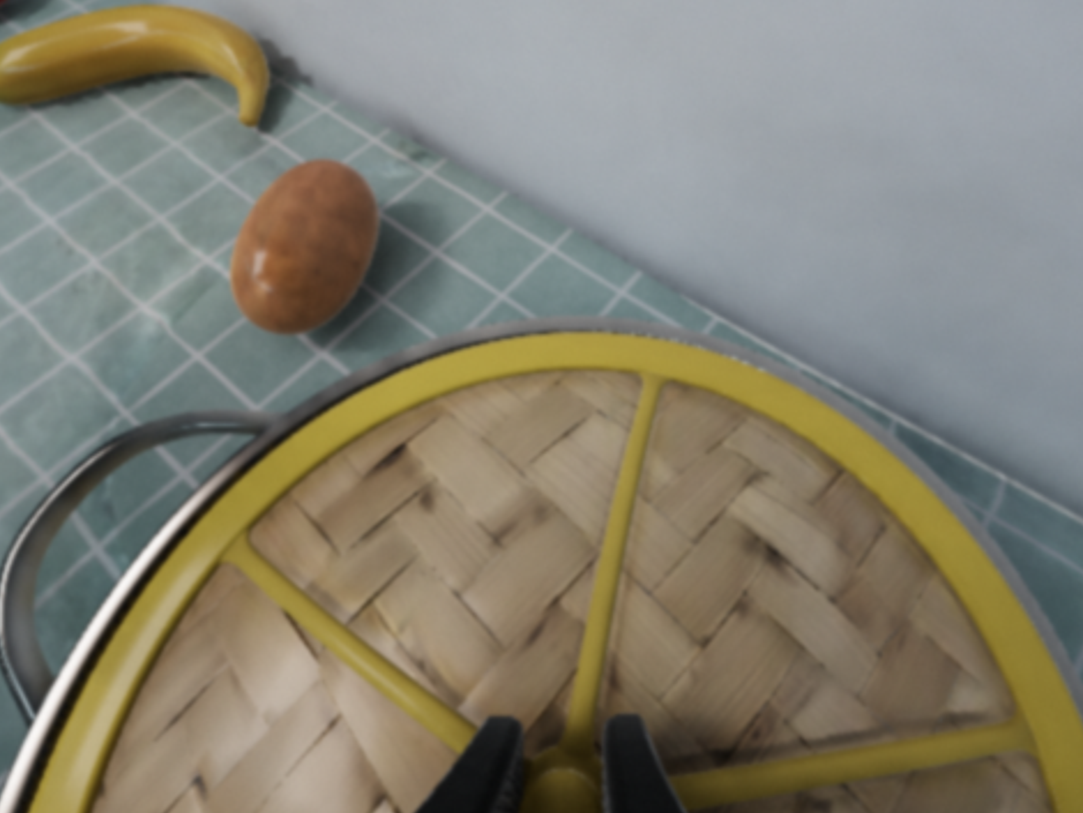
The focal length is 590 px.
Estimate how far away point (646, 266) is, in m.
0.32
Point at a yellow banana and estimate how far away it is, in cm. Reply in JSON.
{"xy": [84, 58], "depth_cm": 36.6}
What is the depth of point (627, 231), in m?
0.31
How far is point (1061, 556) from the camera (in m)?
0.24
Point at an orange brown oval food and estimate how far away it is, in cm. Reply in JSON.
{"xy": [298, 252], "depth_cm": 25.7}
